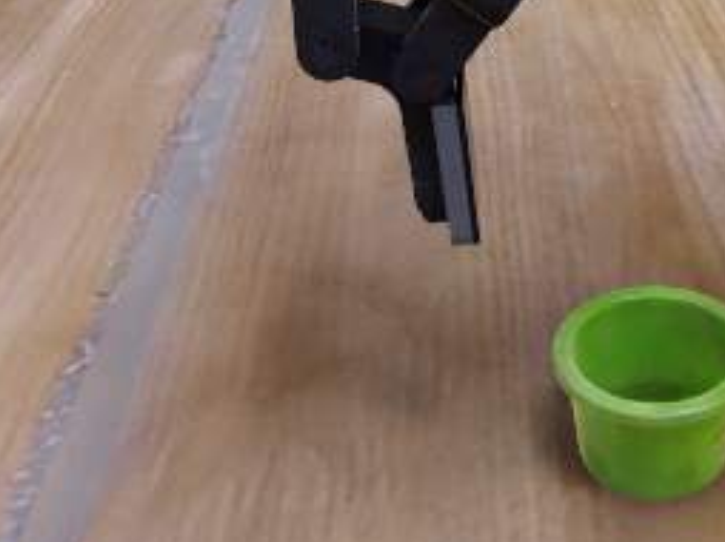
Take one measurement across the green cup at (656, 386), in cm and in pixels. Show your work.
Physical size ≈ 5.7 cm
Opposite edges: (656, 285), (656, 499)
Size in pixels = 499 - 285 = 214 px
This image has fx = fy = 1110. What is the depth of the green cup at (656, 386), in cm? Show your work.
Distance from the camera = focal length × physical size / size in pixels = 1110 × 5.7 / 214 = 29.6 cm
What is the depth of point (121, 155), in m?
0.454
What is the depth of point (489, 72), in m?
0.492
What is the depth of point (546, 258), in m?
0.376
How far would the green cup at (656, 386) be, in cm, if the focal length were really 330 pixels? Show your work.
Distance from the camera = focal length × physical size / size in pixels = 330 × 5.7 / 214 = 8.8 cm
